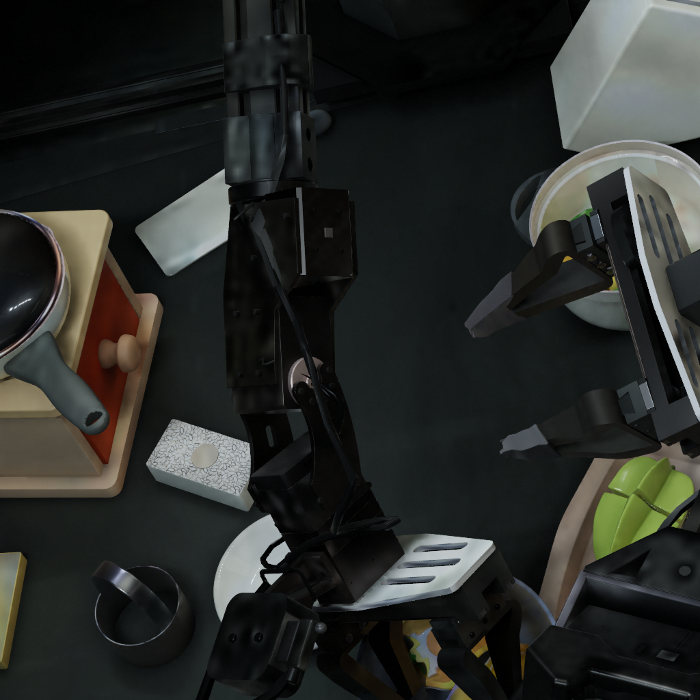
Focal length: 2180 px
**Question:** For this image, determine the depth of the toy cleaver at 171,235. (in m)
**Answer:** 1.50 m

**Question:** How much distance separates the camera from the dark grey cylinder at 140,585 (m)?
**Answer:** 1.28 m

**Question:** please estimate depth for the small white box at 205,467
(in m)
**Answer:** 1.37 m

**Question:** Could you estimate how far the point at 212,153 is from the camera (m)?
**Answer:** 1.54 m

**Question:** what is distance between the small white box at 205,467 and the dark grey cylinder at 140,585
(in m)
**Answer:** 0.12 m

